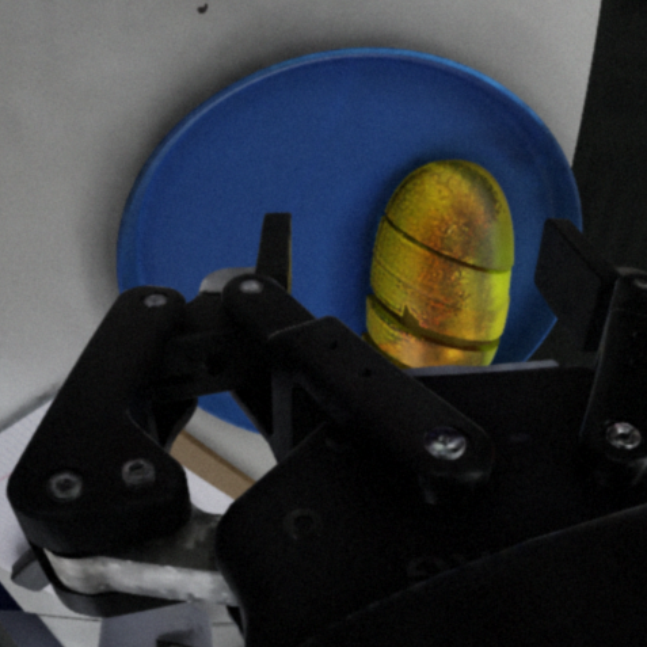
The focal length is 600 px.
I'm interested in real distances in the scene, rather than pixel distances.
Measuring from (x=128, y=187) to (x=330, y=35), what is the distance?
0.404 feet

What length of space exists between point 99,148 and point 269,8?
105mm

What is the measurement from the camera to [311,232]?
0.302 metres

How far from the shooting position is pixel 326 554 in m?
0.069

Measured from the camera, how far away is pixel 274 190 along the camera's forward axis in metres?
0.285

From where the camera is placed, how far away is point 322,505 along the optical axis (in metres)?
0.076

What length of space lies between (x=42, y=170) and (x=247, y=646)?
0.268 m

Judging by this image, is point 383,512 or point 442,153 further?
point 442,153

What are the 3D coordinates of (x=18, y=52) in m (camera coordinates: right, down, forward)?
(-0.143, -0.117, 0.229)

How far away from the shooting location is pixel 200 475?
16.34 inches

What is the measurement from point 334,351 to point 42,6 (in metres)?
0.227

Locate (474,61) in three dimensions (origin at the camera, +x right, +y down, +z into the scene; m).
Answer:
(0.072, -0.122, 0.256)

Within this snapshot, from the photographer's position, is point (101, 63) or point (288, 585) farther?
point (101, 63)

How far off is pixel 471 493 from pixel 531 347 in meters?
0.298

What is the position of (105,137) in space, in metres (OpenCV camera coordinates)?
(-0.105, -0.085, 0.262)

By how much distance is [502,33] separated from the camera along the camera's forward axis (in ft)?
0.814

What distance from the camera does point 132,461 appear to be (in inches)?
3.02

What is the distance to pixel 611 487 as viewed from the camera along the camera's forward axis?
0.074 metres

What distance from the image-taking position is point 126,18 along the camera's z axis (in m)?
0.227

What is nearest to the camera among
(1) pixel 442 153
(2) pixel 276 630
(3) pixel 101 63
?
(2) pixel 276 630

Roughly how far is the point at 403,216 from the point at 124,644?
48.2 centimetres

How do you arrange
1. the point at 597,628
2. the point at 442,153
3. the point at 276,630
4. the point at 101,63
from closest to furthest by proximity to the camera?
the point at 597,628
the point at 276,630
the point at 101,63
the point at 442,153
